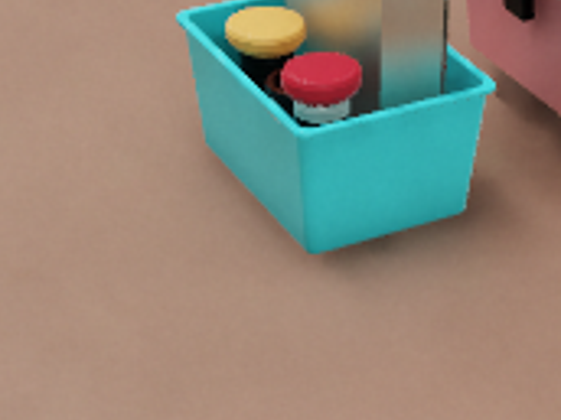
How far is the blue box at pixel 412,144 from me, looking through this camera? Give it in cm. 84.3
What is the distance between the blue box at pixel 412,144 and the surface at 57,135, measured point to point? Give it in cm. 21.8
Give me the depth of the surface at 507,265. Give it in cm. 84.6
